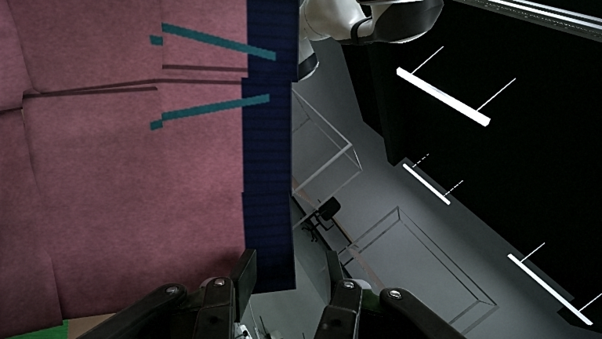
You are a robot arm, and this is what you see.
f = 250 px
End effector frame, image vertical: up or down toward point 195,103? up
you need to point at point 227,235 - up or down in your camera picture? up
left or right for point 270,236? left
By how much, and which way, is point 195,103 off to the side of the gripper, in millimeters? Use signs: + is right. -60
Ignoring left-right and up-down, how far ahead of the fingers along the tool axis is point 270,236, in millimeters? 11
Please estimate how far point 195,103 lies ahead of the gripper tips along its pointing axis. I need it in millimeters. 7
